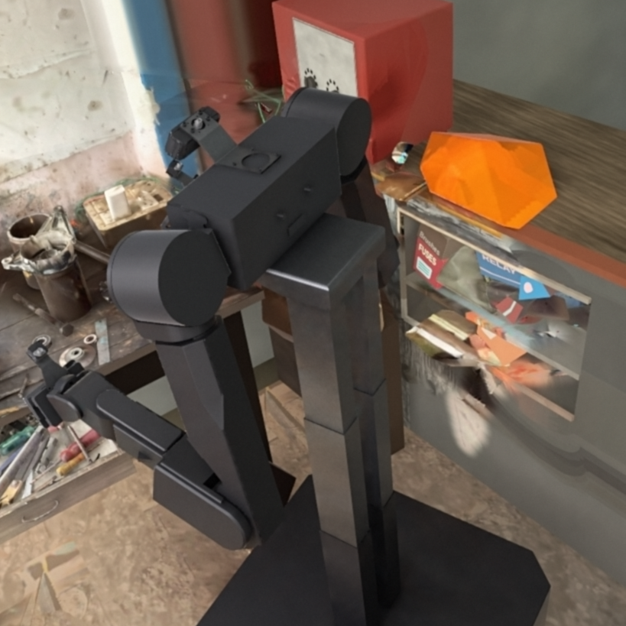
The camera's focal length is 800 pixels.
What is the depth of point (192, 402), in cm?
105.2
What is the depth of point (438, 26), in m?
1.691
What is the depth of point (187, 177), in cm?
165.2
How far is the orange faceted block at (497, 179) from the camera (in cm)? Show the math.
Real size ≈ 28.2 cm
Endpoints: (420, 166), (554, 190)
Size in the image = √((554 − 420)² + (190 − 166)²) = 136 px
Distance = focal length × real size / size in the image = 800 × 28.2 / 136 = 165.9 cm
